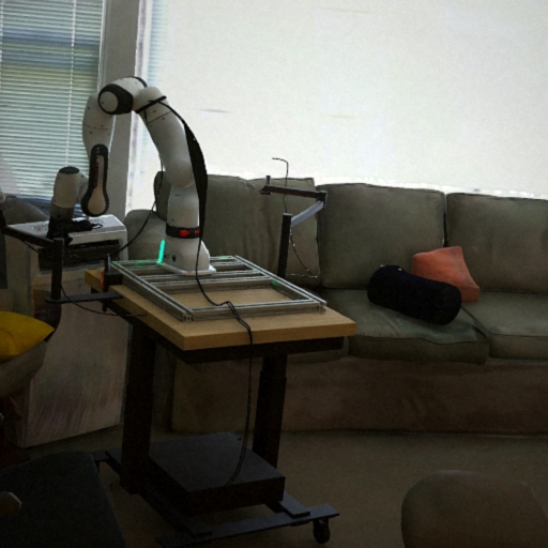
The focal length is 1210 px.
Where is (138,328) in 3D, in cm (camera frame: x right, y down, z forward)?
(-43.2, 17.3, 385.5)

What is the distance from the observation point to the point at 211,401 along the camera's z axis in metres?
4.827

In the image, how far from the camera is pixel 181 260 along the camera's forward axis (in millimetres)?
4067

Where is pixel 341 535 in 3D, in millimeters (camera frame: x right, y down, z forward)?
(233, 896, 4134)

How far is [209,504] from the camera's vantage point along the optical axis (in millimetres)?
3897

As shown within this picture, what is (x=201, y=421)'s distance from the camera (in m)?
4.844

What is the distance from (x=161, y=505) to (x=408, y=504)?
3.073ft

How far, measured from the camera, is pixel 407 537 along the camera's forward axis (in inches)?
131.55

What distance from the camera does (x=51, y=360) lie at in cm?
445.3

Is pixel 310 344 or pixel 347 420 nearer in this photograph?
pixel 310 344

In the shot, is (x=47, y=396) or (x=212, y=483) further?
(x=47, y=396)

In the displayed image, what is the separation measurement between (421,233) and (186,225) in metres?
1.723

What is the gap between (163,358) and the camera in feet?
16.441

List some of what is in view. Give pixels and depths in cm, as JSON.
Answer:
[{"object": "dark bolster pillow", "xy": [434, 299], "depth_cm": 501.4}, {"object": "sofa", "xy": [405, 404], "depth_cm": 500.9}]

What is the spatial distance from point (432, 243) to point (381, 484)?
54.80 inches

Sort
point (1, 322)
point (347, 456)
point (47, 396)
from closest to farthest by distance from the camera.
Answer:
point (1, 322)
point (47, 396)
point (347, 456)

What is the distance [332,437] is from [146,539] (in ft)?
3.950

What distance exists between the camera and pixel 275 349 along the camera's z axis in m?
3.741
